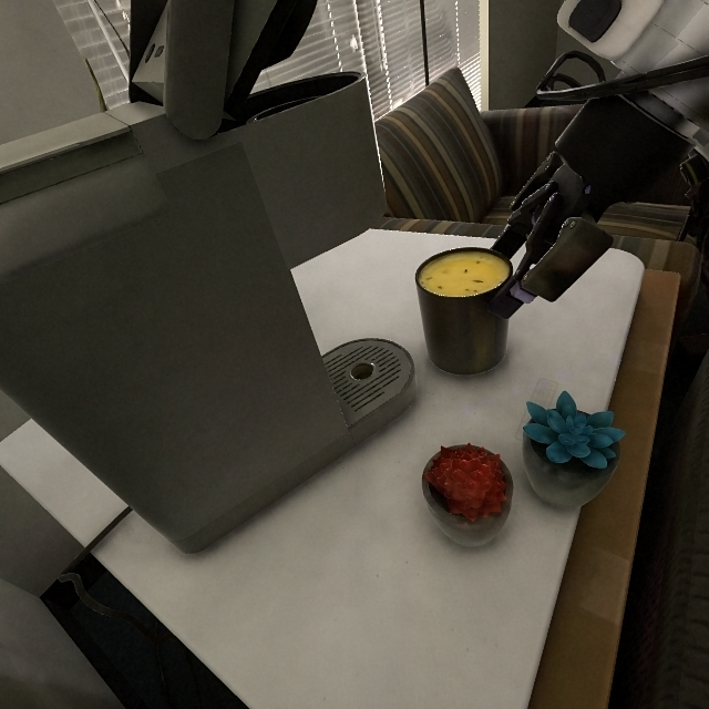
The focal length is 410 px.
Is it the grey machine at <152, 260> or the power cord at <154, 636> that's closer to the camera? the grey machine
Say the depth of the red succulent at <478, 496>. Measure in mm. 263 millimetres
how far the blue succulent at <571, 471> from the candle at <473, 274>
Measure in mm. 195 millimetres
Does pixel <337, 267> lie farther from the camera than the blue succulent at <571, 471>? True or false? true
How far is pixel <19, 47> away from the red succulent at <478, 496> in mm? 1033 millimetres
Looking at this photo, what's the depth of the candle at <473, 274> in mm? 393 millimetres
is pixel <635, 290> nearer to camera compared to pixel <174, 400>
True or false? false
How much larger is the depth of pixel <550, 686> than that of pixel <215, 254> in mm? 36 millimetres
